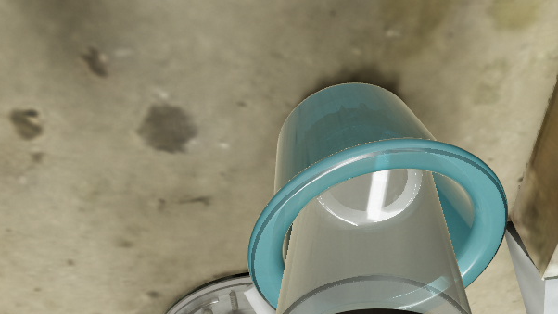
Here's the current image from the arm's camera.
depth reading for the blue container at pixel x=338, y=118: 16.1 cm.
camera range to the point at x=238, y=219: 22.6 cm.
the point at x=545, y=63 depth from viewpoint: 19.0 cm.
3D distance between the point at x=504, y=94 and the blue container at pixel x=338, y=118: 8.3 cm.
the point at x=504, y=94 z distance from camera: 19.7 cm.
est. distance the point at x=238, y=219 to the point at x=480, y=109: 11.4 cm.
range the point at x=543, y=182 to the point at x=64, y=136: 19.2 cm.
